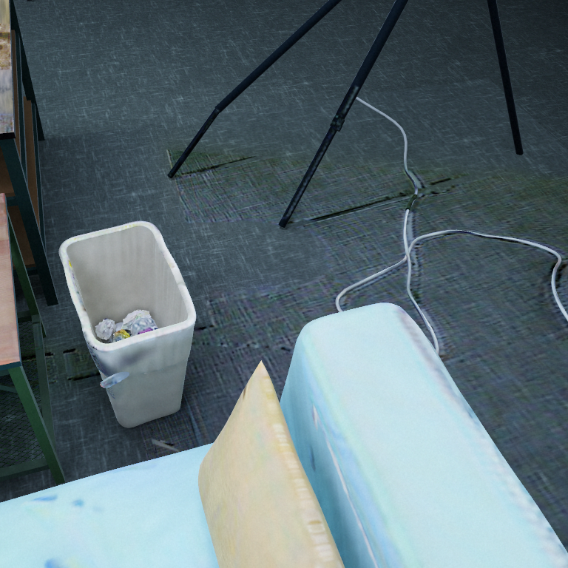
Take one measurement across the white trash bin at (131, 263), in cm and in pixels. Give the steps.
True span ≈ 47.3 cm
Opposite edges: (108, 228), (169, 414)
Apparent span = √((169 - 108)² + (414 - 228)²) = 196 px
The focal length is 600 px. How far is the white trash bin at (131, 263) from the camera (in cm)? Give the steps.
Distance from the camera = focal length · true span / apparent span = 600 · 47.3 / 196 = 144.8 cm
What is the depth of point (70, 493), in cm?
88.0
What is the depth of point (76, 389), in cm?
152.7
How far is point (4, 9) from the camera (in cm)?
163.0
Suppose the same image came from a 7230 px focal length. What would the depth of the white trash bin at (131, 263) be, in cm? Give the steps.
Distance from the camera = focal length · true span / apparent span = 7230 · 47.3 / 196 = 1744.8 cm
